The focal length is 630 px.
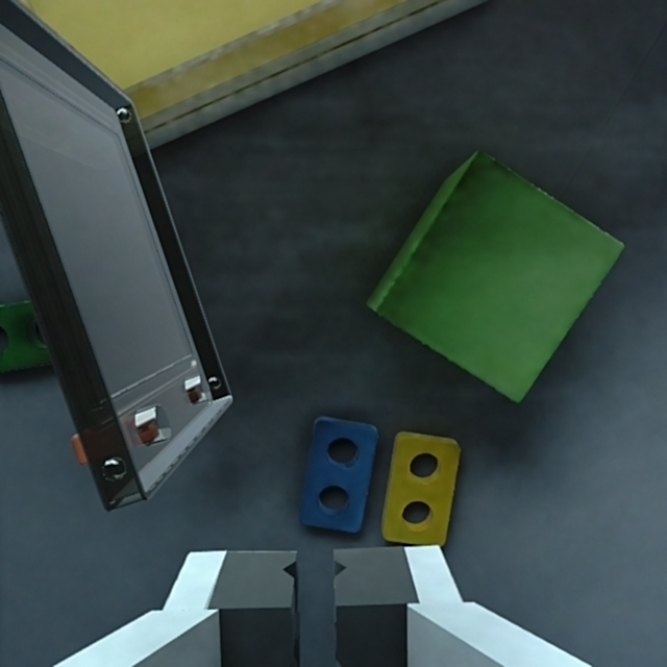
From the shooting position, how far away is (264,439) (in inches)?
10.40

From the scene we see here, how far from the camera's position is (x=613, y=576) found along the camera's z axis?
268mm

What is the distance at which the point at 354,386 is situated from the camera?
10.31 inches

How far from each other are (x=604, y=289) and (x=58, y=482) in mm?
240

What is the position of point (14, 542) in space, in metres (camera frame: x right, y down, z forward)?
(-0.135, 0.089, 0.269)

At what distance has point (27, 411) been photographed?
264mm

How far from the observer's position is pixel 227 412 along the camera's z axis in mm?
263

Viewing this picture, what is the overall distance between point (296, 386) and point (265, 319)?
30 millimetres

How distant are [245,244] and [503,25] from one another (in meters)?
0.133

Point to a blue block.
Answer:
(355, 482)

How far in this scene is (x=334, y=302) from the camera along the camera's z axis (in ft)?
0.850

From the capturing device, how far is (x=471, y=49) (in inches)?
9.85

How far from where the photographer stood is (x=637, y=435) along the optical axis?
263 millimetres

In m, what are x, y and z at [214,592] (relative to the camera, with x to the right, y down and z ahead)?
(-0.014, 0.030, 0.074)

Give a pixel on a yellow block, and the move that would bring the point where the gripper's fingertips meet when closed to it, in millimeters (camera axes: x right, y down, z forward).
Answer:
(391, 527), offset (26, 42, 168)

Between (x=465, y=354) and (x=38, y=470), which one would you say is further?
(x=38, y=470)

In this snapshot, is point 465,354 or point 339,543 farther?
point 339,543

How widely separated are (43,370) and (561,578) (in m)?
0.234

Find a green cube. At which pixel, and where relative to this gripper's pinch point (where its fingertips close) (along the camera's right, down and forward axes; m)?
(479, 277), offset (0.048, -0.054, 0.105)

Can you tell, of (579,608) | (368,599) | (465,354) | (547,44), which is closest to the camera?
(368,599)
